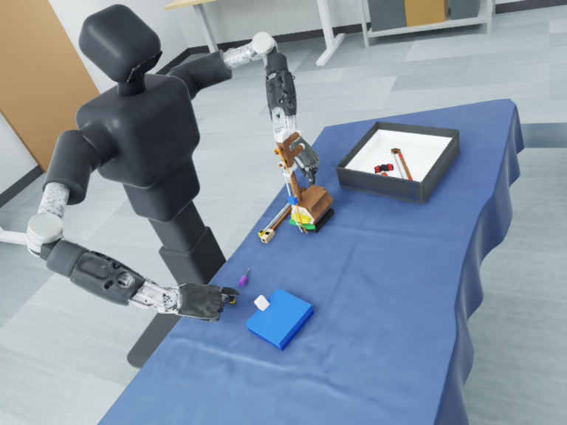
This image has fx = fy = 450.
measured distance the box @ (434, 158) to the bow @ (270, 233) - 0.5 m
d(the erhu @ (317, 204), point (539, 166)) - 1.6 m
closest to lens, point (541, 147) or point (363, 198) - point (363, 198)
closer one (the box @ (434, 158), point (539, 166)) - the box @ (434, 158)
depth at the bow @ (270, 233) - 1.2 m
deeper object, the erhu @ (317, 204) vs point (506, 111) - point (506, 111)
